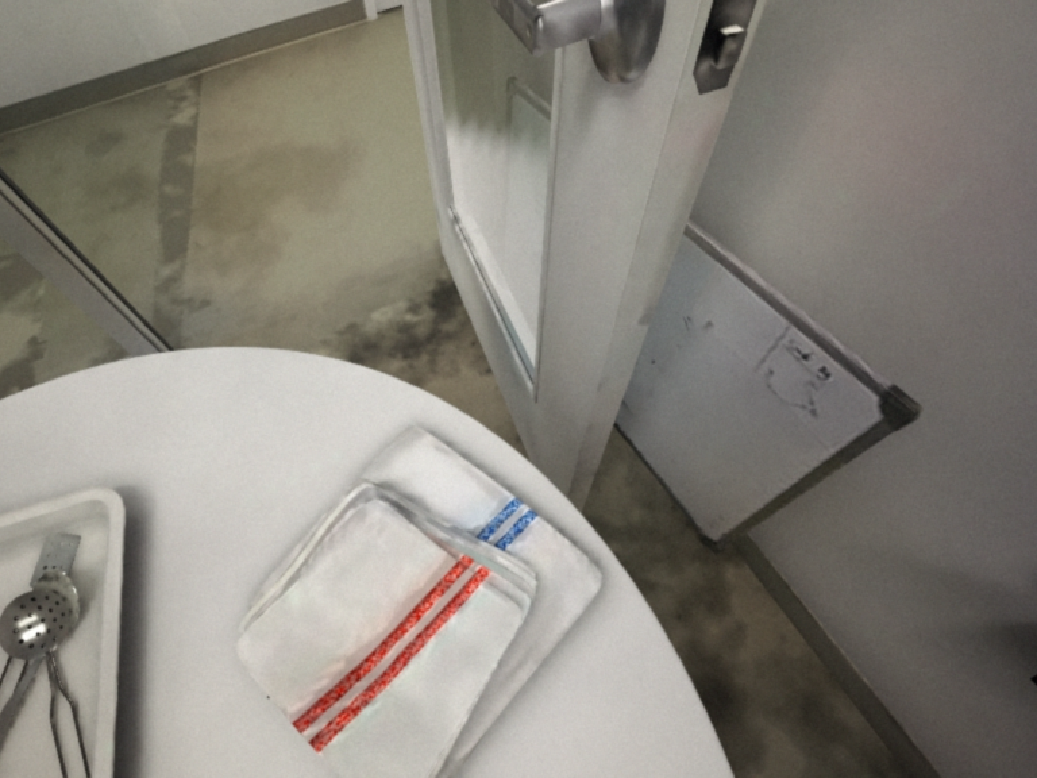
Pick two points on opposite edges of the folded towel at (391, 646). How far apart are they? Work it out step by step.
Physical size ≈ 16.6 cm
Edge pixels: (275, 582), (479, 696)
Size in pixels = √((479 − 275)² + (696 − 582)²) = 234 px
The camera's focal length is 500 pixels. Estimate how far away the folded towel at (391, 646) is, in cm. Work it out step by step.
Distance = focal length × physical size / size in pixels = 500 × 16.6 / 234 = 35.5 cm
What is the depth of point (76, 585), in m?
0.41
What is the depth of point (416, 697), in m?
0.32
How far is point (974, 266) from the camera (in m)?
0.47
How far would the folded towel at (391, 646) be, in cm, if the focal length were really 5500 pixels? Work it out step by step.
Distance = focal length × physical size / size in pixels = 5500 × 16.6 / 234 = 390.2 cm
